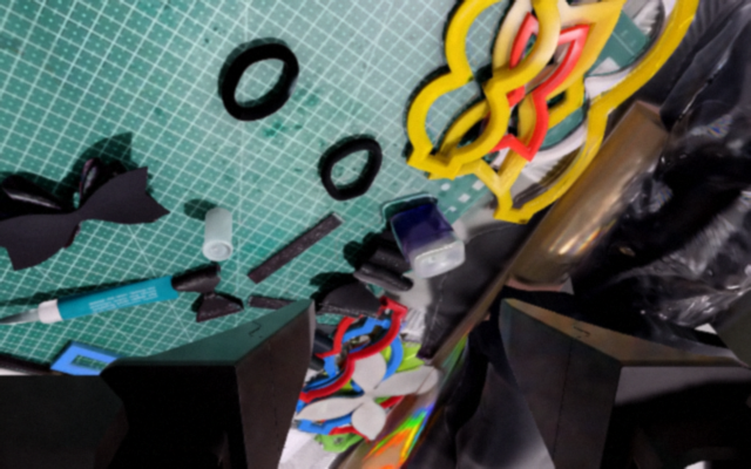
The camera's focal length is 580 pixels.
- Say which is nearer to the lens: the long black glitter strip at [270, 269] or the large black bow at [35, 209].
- The large black bow.
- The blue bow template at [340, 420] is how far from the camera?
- 545 mm.
